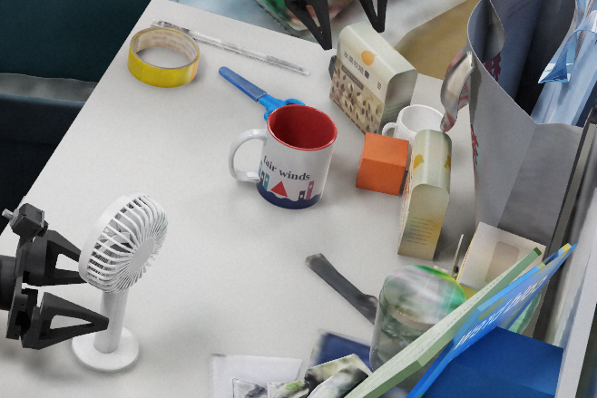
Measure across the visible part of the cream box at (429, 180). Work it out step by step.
Physical span: about 14.8 cm
Edge pixels: (412, 257), (440, 131)
Span in pixels = sqrt((440 - 412)^2 + (257 - 131)^2) = 129 px
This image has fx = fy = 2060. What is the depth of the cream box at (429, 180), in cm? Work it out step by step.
Distance = focal length * physical span / span in pixels = 2060 * 14.8 / 129 = 236.3 cm
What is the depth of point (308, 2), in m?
2.483
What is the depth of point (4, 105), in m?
2.857
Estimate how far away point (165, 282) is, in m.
2.302
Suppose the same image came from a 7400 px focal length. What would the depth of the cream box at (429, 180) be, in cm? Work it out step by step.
Distance = focal length * physical span / span in pixels = 7400 * 14.8 / 129 = 849.0 cm
